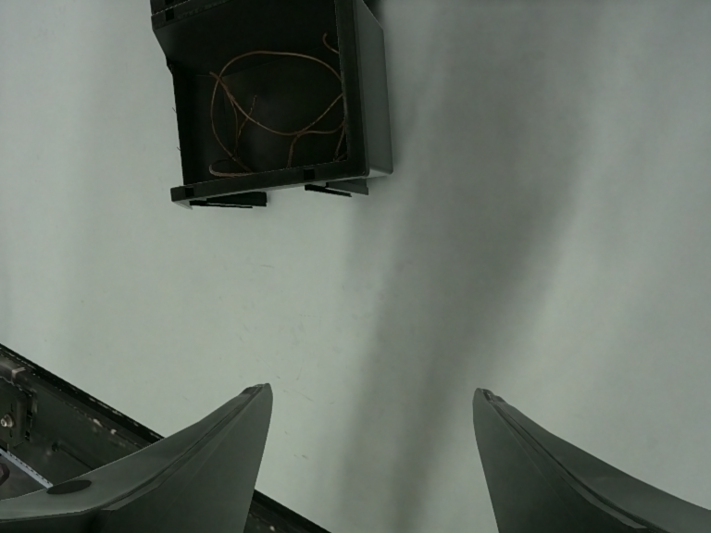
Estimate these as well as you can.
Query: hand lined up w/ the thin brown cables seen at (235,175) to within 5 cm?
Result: No
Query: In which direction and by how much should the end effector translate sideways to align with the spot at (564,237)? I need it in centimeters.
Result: It's 12.0 cm right.
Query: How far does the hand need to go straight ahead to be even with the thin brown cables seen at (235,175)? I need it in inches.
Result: 5.6 in forward.
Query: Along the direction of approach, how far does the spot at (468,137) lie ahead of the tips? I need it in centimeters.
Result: The spot at (468,137): 18.5 cm.
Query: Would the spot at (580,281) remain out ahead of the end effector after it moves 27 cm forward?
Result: No
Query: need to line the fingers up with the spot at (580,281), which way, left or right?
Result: That's right.
